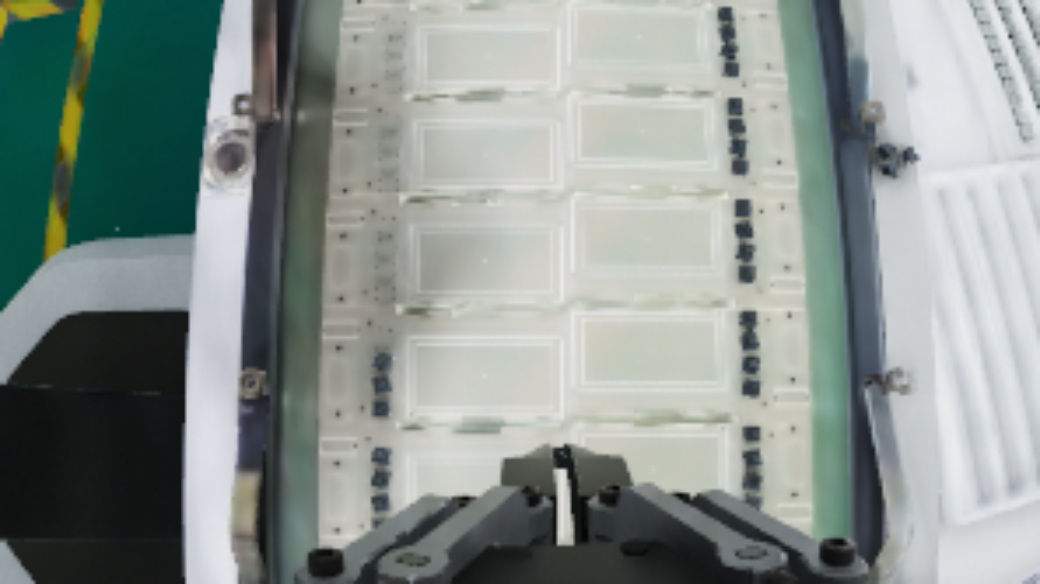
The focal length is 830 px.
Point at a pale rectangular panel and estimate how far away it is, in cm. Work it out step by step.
Location: (555, 372)
Endpoints: (326, 236), (801, 236)
Span in the image = 801 - 326 = 475 px
True span: about 18.6 cm
Depth = focal length * true span / span in the image = 830 * 18.6 / 475 = 32.5 cm
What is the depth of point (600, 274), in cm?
30.9
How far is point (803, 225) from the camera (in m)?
0.311
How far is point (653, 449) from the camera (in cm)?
30.2
